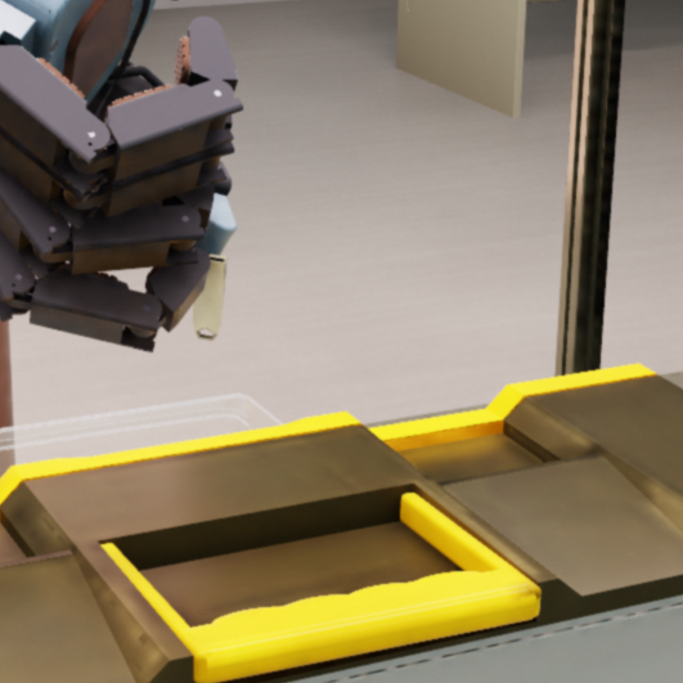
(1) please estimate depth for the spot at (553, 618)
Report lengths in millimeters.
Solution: 600
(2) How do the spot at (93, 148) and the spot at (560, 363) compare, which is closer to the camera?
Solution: spot at (93, 148)
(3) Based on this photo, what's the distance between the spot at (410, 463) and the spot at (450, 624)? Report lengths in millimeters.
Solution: 103
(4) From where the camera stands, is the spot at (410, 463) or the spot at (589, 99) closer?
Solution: spot at (410, 463)
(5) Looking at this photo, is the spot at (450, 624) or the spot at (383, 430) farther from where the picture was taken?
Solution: spot at (383, 430)
